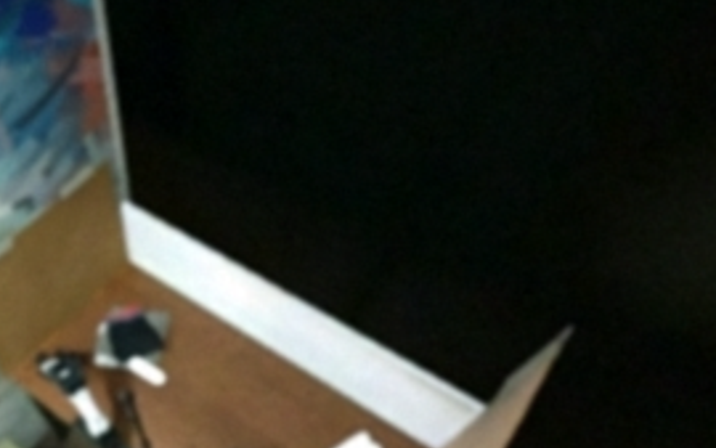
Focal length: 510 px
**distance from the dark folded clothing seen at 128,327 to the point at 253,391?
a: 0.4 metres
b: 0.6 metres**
b

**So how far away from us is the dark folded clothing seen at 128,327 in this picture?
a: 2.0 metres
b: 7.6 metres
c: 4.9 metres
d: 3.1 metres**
a

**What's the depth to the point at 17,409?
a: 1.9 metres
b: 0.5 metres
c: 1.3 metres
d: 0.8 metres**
a

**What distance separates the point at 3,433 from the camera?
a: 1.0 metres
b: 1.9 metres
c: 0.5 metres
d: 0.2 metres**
b

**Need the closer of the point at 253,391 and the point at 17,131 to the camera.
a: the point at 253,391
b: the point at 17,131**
b

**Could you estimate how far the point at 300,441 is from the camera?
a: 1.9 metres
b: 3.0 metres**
a

